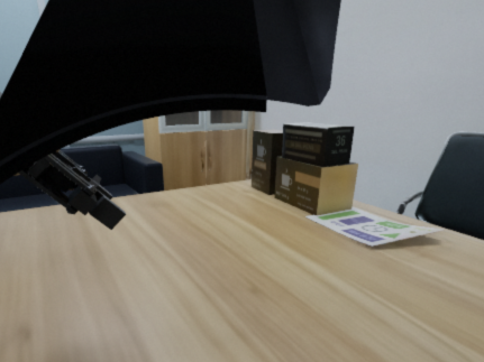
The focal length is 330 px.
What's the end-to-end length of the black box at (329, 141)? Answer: 14.3 cm
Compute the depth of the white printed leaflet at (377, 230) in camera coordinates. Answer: 58.1 cm
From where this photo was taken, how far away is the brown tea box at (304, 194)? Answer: 68.6 cm
